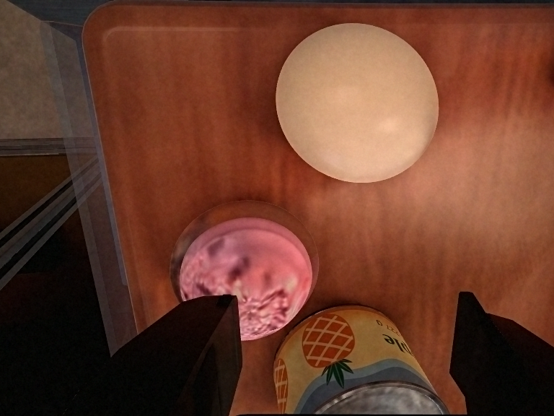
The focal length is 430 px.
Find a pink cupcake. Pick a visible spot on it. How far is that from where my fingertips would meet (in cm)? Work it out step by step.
Where the fingertips would meet: at (345, 326), depth ≈ 10.5 cm
Pink cupcake: at (253, 262), depth ≈ 12.9 cm
Forward = object depth − fingertip depth = 12.9 − 10.5 = 2.4 cm
Right of the fingertips ≈ -2.6 cm
Down from the fingertips ≈ -1.3 cm
Straight-line distance = √(forward² + right² + down²) = √(2.4² + (-2.6)² + (-1.3)²) = 3.8 cm
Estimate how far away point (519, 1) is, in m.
0.267
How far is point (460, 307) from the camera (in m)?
0.097
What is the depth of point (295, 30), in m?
0.153
